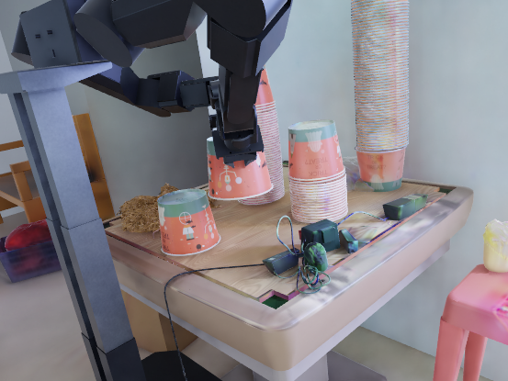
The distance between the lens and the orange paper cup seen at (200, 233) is 1125mm.
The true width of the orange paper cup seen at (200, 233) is 140mm.
